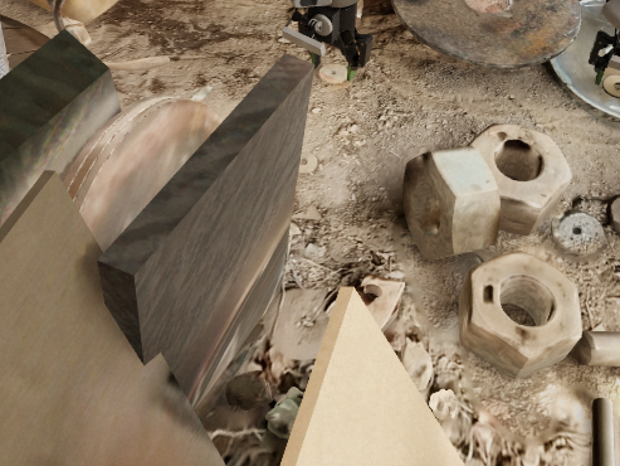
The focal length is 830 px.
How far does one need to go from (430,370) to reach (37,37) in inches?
38.77

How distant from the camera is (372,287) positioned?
1205 millimetres

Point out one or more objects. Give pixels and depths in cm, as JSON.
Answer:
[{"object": "hexagonal metal block", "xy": [445, 208], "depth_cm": 118.0}]

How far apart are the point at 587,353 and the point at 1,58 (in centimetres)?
97.0

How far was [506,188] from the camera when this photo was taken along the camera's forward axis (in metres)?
1.277

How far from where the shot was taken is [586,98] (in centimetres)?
150.1

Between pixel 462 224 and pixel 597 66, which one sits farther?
pixel 597 66

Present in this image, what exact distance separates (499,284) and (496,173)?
0.209 metres

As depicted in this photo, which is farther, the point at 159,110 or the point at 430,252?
the point at 430,252

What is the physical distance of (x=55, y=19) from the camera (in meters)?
1.292

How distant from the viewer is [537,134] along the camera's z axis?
134.2cm

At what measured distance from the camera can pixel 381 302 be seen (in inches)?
46.31

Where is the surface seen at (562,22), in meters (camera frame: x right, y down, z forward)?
(0.484, -0.403, 1.562)

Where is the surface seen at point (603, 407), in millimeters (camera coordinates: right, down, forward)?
(399, 237, 1126)

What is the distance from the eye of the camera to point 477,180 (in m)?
1.188

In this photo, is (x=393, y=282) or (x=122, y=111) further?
(x=393, y=282)

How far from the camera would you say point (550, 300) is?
1169mm

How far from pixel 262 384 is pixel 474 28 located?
82.4 cm
